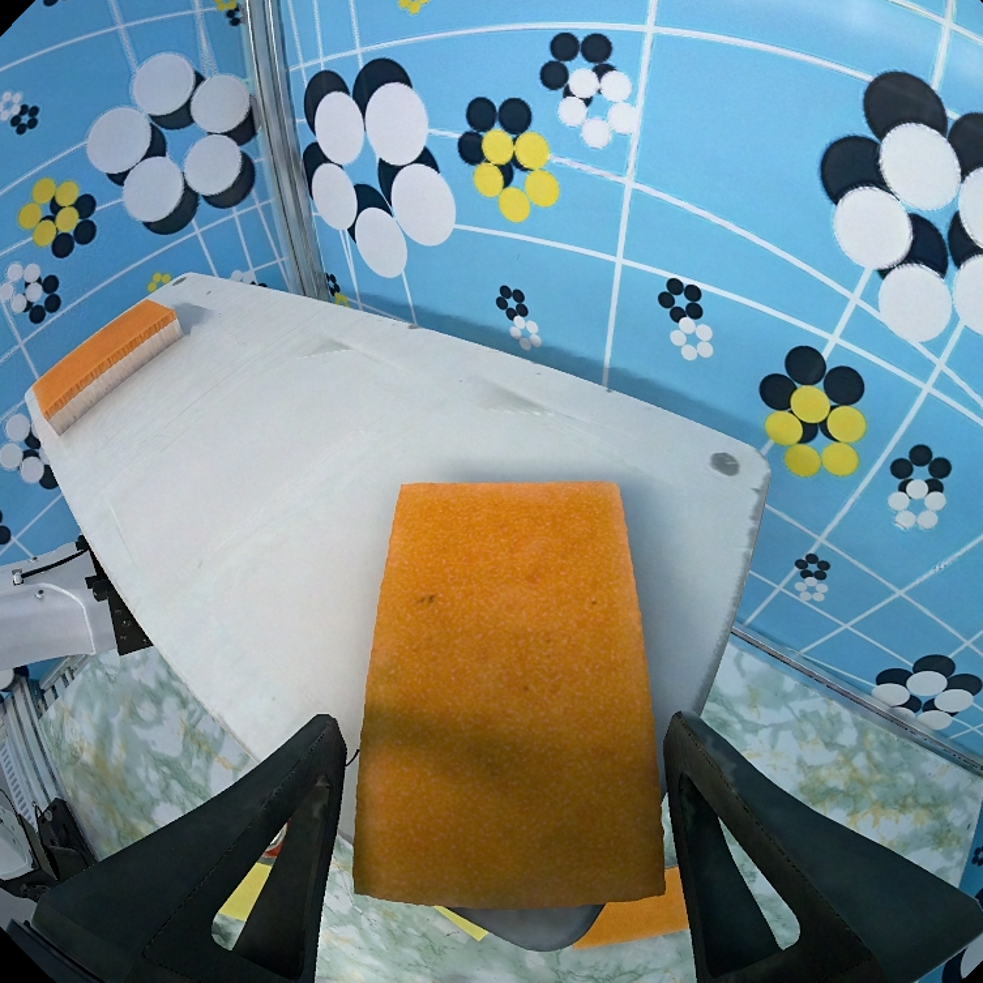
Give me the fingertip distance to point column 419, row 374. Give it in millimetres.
about 168 mm
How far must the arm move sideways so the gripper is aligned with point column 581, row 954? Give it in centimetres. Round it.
right: 7 cm
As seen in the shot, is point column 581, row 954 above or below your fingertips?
below
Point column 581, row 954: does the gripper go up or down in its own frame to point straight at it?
down
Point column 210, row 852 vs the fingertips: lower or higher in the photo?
lower
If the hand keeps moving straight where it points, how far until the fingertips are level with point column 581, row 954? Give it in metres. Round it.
about 0.02 m
